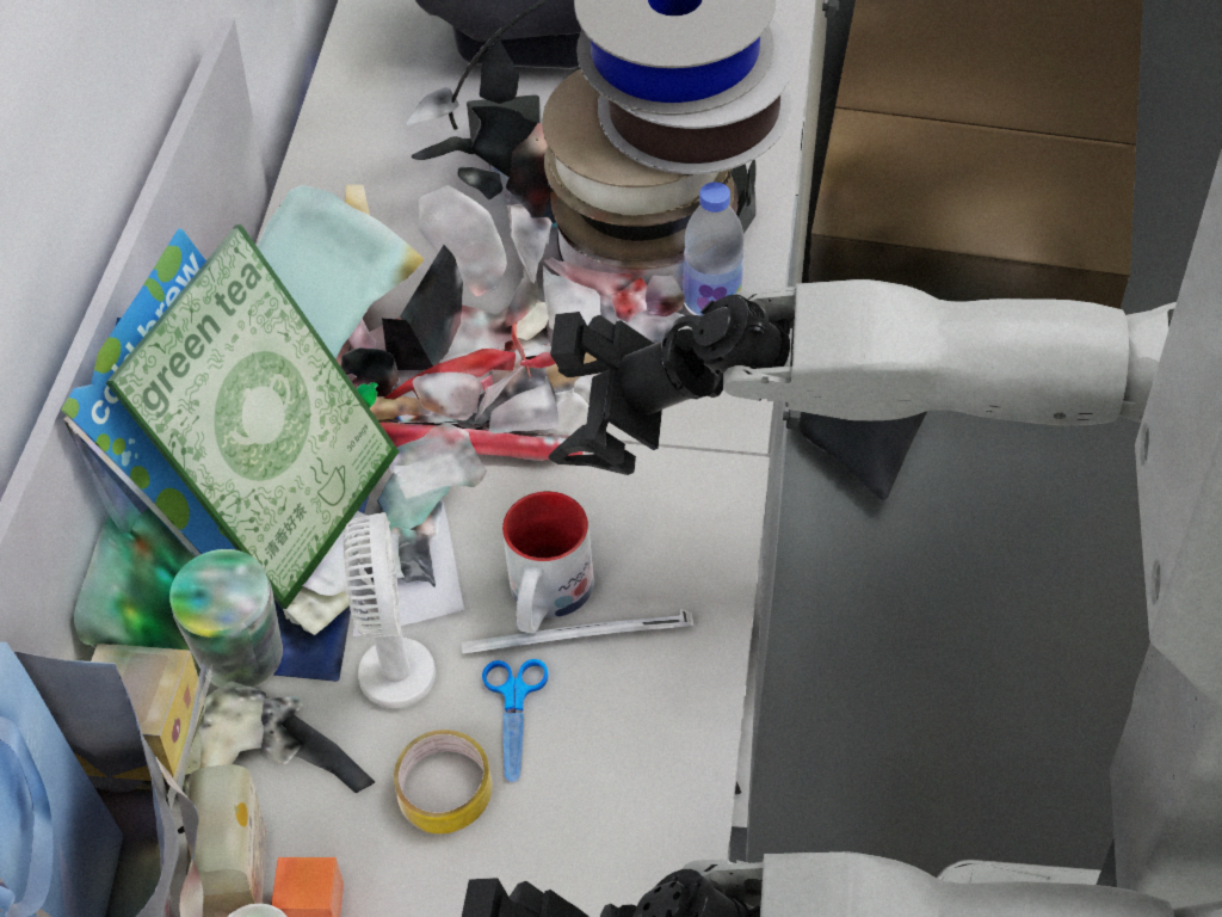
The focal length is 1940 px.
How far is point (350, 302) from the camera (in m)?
1.999
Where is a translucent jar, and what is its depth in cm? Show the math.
Position in the image: (207, 608)
Opposite edges: (210, 551), (242, 687)
Span in the image = √((242 - 210)² + (687 - 551)²) = 140 px
Actual span ≈ 13.3 cm
Distance from the camera = focal length × actual span / span in the image = 1940 × 13.3 / 140 = 184.3 cm
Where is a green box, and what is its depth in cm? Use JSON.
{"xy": [283, 506], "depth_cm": 181.7}
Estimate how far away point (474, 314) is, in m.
2.075
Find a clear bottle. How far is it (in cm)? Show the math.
Position in the image: (714, 282)
Opposite edges: (684, 248), (743, 248)
Span in the image = 743 - 684 = 59 px
Actual span ≈ 6.1 cm
Distance from the camera = focal length × actual span / span in the image = 1940 × 6.1 / 59 = 200.6 cm
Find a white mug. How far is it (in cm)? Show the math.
Position in the image: (532, 545)
Opposite edges: (540, 492), (558, 617)
Span in the image = √((558 - 540)² + (617 - 492)²) = 126 px
Actual span ≈ 12.2 cm
Distance from the camera = focal length × actual span / span in the image = 1940 × 12.2 / 126 = 187.8 cm
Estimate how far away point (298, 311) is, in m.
1.824
